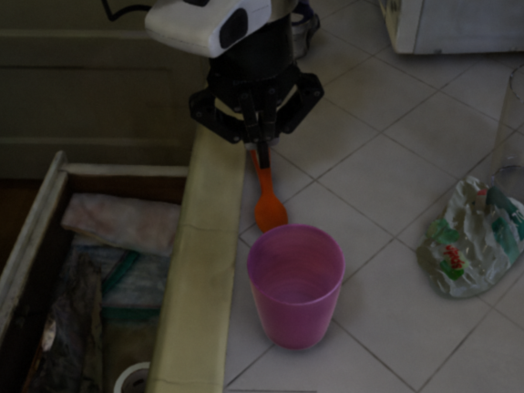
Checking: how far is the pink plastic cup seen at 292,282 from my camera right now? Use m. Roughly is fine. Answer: approx. 0.52 m
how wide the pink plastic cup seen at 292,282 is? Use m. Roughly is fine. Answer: approx. 0.07 m
